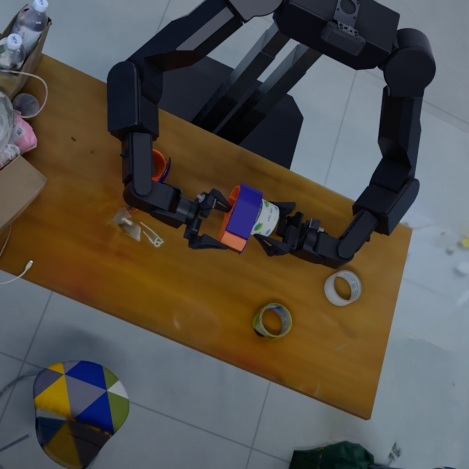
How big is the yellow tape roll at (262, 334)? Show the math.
Real size ≈ 9.7 cm
Edges: (254, 331), (289, 313)
Apparent size = √((289 - 254)² + (331 - 313)²) = 39 px
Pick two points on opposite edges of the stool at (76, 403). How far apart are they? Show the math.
Real size ≈ 25.5 cm
Edges: (36, 435), (114, 374)
Apparent size = √((114 - 36)² + (435 - 374)²) = 99 px
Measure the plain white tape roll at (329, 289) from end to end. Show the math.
Real size ≈ 9.6 cm
Edges: (326, 296), (359, 279)
Apparent size = √((359 - 326)² + (296 - 279)²) = 37 px
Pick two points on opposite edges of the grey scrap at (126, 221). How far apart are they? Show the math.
Real size ≈ 7.1 cm
Edges: (114, 215), (140, 228)
Apparent size = √((140 - 114)² + (228 - 215)²) = 29 px
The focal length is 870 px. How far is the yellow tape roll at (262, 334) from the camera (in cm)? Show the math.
Distance = focal length × real size / apparent size = 870 × 9.7 / 39 = 216.4 cm
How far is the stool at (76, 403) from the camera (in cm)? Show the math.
Distance = focal length × real size / apparent size = 870 × 25.5 / 99 = 224.1 cm
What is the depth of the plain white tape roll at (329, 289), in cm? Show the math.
Distance = focal length × real size / apparent size = 870 × 9.6 / 37 = 225.7 cm
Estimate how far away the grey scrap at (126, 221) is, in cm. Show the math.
Distance = focal length × real size / apparent size = 870 × 7.1 / 29 = 213.0 cm
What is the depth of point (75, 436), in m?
2.25
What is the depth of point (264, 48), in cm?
228.6
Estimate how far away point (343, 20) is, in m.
1.93
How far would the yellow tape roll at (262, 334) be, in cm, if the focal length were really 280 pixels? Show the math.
Distance = focal length × real size / apparent size = 280 × 9.7 / 39 = 69.6 cm
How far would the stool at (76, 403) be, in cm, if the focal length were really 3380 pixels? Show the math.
Distance = focal length × real size / apparent size = 3380 × 25.5 / 99 = 870.6 cm
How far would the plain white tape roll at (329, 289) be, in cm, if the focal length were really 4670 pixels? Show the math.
Distance = focal length × real size / apparent size = 4670 × 9.6 / 37 = 1211.7 cm
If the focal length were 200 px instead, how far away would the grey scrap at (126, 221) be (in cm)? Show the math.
Distance = focal length × real size / apparent size = 200 × 7.1 / 29 = 49.0 cm
